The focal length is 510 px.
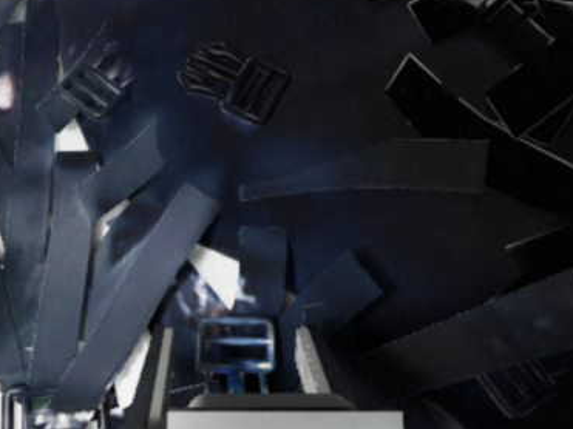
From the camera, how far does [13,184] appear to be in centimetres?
22.9

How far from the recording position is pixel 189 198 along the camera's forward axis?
0.702 ft

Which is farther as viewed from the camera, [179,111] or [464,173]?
[179,111]

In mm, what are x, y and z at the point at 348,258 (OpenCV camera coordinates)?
(22, 16, 193)

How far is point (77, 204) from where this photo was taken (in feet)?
0.729

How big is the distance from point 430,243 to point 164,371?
4.22 inches

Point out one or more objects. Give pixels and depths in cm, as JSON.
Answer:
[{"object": "strap slider buckle", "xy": [36, 420], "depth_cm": 19.3}, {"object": "dark strap", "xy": [508, 326], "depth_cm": 16.7}]

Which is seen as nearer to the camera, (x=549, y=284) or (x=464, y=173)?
(x=549, y=284)

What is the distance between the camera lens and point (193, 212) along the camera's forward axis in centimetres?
21.3

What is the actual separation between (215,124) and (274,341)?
90 mm

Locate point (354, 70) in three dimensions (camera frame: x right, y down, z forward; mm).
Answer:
(24, -54, 194)

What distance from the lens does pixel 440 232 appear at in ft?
0.643

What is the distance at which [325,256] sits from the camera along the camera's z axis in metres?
0.215

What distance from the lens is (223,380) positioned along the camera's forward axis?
8.24 inches

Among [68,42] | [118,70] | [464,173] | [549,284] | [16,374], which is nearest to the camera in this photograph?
[549,284]

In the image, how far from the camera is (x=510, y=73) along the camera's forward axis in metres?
0.182

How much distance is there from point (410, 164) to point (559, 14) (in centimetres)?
6.8

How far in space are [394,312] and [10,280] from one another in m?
0.164
